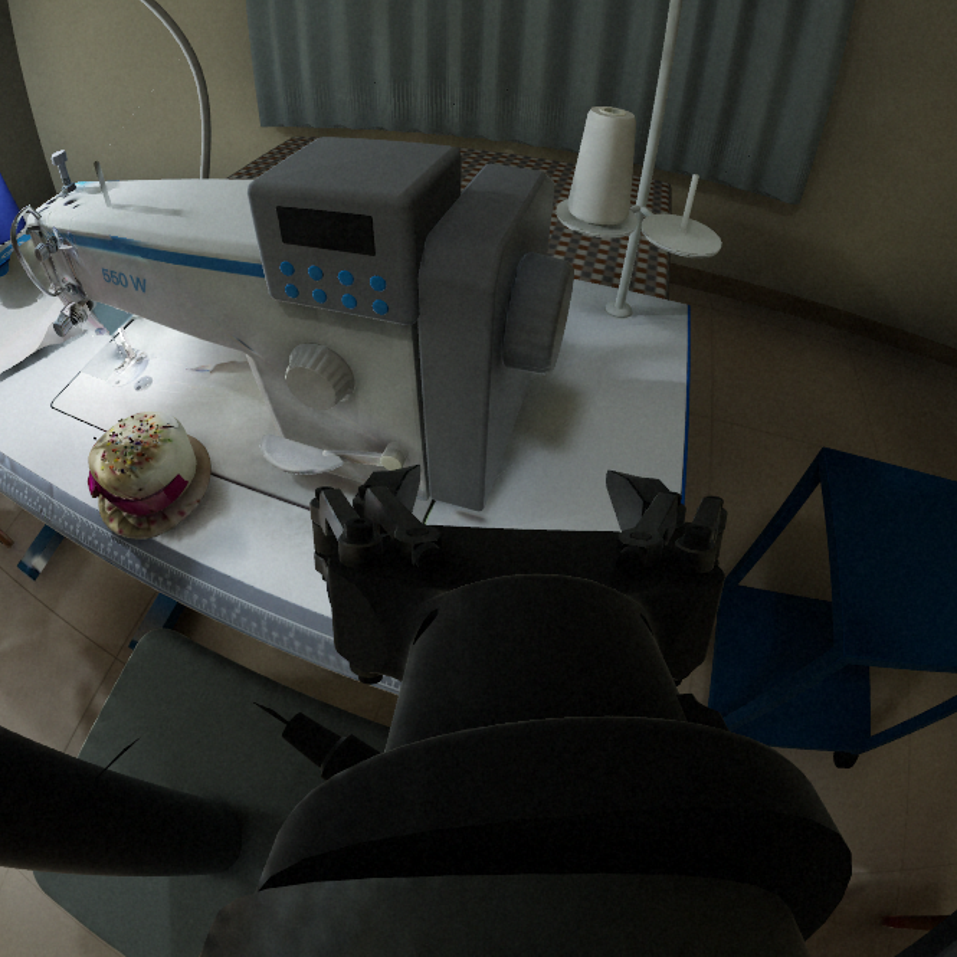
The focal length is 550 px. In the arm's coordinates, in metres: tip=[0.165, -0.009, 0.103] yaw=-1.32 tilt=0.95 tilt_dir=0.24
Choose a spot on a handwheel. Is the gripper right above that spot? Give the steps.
Handwheel: at (547, 318)
Spot straight below the gripper: (493, 633)
Gap right in the image: about 0.020 m
Gap up in the image: about 0.115 m
Image right, in the arm's axes = (cos(yaw), sin(yaw)) = (cos(-1.32), sin(-1.32)) = (0.248, -0.969)
Image up, in the arm's axes = (-sin(yaw), cos(yaw)) = (0.969, 0.248)
Move = gap right * image right + gap up * image up = 0.020 * (0.248, -0.969) + 0.115 * (0.969, 0.248) = (0.116, 0.009) m
Goal = tip + move = (0.165, -0.009) + (0.116, 0.009) = (0.281, 0.000) m
Distance to move = sqrt(0.116^2 + 0.009^2) = 0.116 m
Lined up (within 0.02 m)? 0.116 >= 0.02, so no
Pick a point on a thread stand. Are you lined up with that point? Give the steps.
Thread stand: at (668, 230)
Spot straight below the gripper: (493, 633)
Gap right in the image: about 0.155 m
Gap up in the image: about 0.333 m
Image right, in the arm's axes = (cos(yaw), sin(yaw)) = (cos(-1.32), sin(-1.32)) = (0.248, -0.969)
Image up, in the arm's axes = (-sin(yaw), cos(yaw)) = (0.969, 0.248)
Move = gap right * image right + gap up * image up = 0.155 * (0.248, -0.969) + 0.333 * (0.969, 0.248) = (0.361, -0.068) m
Goal = tip + move = (0.165, -0.009) + (0.361, -0.068) = (0.526, -0.077) m
Distance to move = sqrt(0.361^2 + (-0.068)^2) = 0.367 m
Lined up (within 0.02 m)? 0.367 >= 0.02, so no
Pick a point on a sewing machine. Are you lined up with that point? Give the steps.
Sewing machine: at (297, 236)
Spot straight below the gripper: (493, 633)
Gap right in the image: about -0.121 m
Gap up in the image: about 0.116 m
Image right, in the arm's axes = (cos(yaw), sin(yaw)) = (cos(-1.32), sin(-1.32)) = (0.248, -0.969)
Image up, in the arm's axes = (-sin(yaw), cos(yaw)) = (0.969, 0.248)
Move = gap right * image right + gap up * image up = -0.121 * (0.248, -0.969) + 0.116 * (0.969, 0.248) = (0.082, 0.146) m
Goal = tip + move = (0.165, -0.009) + (0.082, 0.146) = (0.247, 0.137) m
Distance to move = sqrt(0.082^2 + 0.146^2) = 0.167 m
Lined up (within 0.02 m)? 0.167 >= 0.02, so no
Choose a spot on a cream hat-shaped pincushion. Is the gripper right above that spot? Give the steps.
Cream hat-shaped pincushion: at (159, 482)
Spot straight below the gripper: (493, 633)
Gap right in the image: about -0.283 m
Gap up in the image: about 0.081 m
Image right, in the arm's axes = (cos(yaw), sin(yaw)) = (cos(-1.32), sin(-1.32)) = (0.248, -0.969)
Image up, in the arm's axes = (-sin(yaw), cos(yaw)) = (0.969, 0.248)
Move = gap right * image right + gap up * image up = -0.283 * (0.248, -0.969) + 0.081 * (0.969, 0.248) = (0.008, 0.294) m
Goal = tip + move = (0.165, -0.009) + (0.008, 0.294) = (0.173, 0.285) m
Distance to move = sqrt(0.008^2 + 0.294^2) = 0.294 m
Lined up (within 0.02 m)? 0.294 >= 0.02, so no
